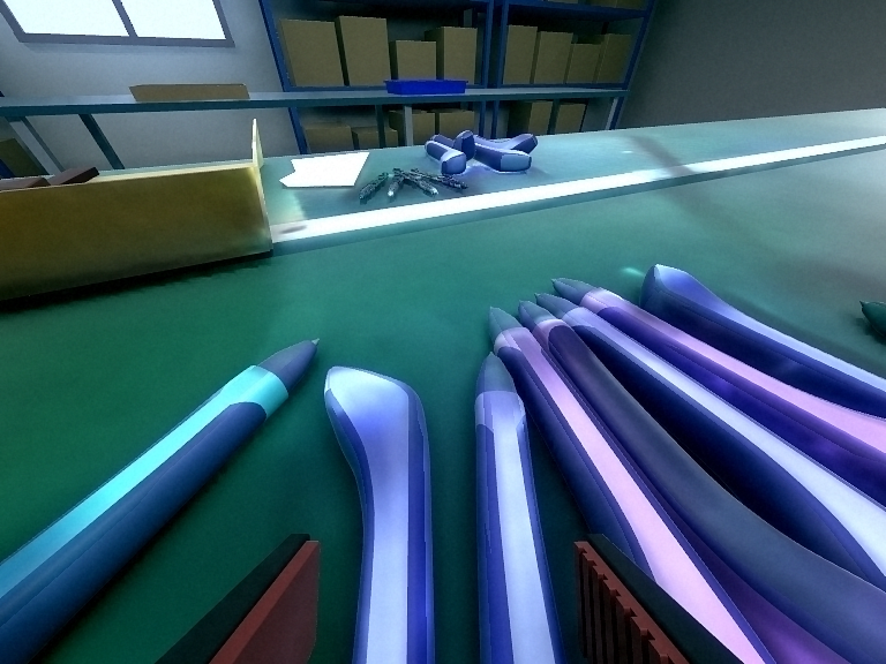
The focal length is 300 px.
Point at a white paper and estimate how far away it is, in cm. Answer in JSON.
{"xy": [344, 170], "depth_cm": 38.9}
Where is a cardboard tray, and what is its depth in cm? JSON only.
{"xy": [75, 231], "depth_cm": 17.5}
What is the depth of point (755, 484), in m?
0.096
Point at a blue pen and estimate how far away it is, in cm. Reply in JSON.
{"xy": [178, 465], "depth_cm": 9.6}
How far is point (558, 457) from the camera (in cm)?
10.6
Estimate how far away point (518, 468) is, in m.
0.093
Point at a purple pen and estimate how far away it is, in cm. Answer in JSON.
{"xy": [507, 574], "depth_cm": 7.3}
